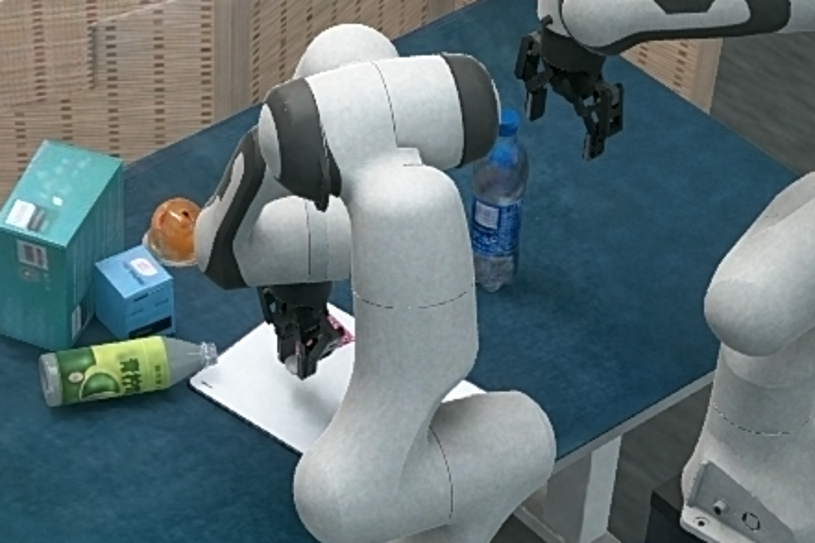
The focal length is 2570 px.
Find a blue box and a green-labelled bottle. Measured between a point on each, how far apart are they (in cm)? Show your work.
Blue box: at (128, 281), depth ~ 297.9 cm
Green-labelled bottle: at (80, 366), depth ~ 290.9 cm
Offset across the image ~ 11.1 cm
Depth offset = 297.9 - 290.9 = 7.0 cm
Distance = sqrt(offset across the image**2 + depth offset**2) = sqrt(11.1**2 + 7.0**2) = 13.1 cm
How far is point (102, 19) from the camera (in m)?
3.537
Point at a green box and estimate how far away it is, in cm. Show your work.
Position in the image: (39, 229)
Edges: (24, 341), (86, 149)
Size in the image = sqrt((86 - 24)**2 + (341 - 149)**2) = 202 px
True size ~ 23.7 cm
Distance from the camera = focal length * true size / size in the image = 2570 * 23.7 / 202 = 301.5 cm
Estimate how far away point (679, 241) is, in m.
3.204
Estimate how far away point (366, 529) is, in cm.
233.0
